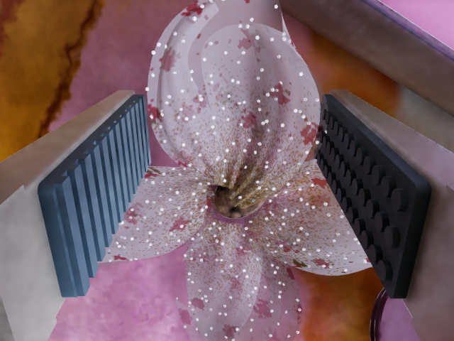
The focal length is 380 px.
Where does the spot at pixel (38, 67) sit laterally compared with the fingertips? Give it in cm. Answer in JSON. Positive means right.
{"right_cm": -6.3}
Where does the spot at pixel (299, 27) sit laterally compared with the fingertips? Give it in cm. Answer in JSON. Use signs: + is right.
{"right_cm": 2.1}
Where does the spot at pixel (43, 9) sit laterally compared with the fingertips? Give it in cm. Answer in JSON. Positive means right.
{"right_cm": -6.0}
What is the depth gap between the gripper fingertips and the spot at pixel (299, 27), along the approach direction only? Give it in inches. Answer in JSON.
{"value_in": 1.0}
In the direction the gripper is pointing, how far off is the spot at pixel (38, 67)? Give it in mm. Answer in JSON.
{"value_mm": 27}
